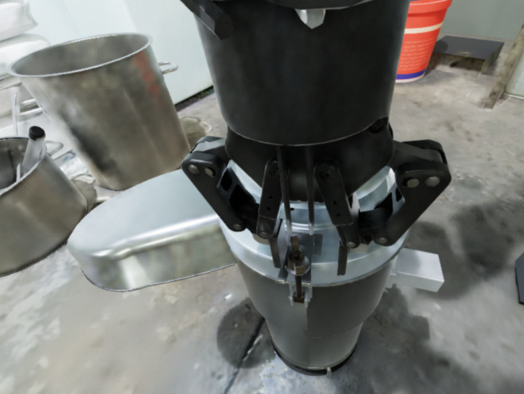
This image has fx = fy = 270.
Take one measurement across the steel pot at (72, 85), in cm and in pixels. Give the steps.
True size ≈ 54.9 cm
Opposite edges: (85, 37), (116, 190)
Apparent size = sqrt((116 - 85)^2 + (190 - 37)^2) = 156 px
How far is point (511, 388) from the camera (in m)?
0.505
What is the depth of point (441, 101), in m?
1.271
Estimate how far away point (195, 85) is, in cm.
143.0
